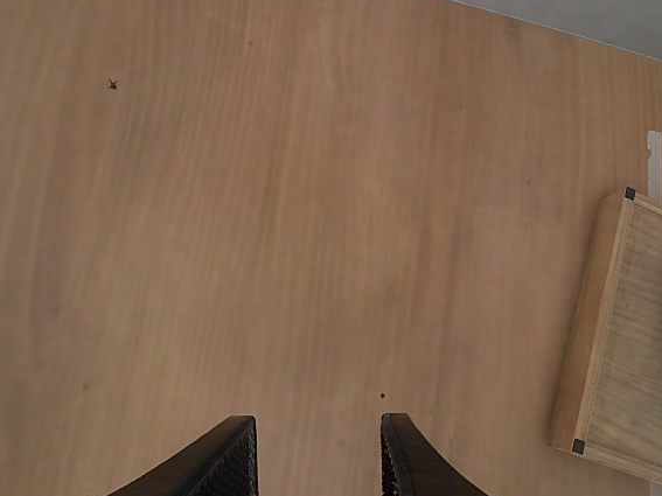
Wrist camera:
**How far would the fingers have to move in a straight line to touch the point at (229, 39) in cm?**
25.0 centimeters

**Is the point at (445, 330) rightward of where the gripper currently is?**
yes

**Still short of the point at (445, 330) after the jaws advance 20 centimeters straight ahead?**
no

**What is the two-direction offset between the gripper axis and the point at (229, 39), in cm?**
7.0 centimeters left, 14.5 centimeters up

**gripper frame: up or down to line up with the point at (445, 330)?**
down

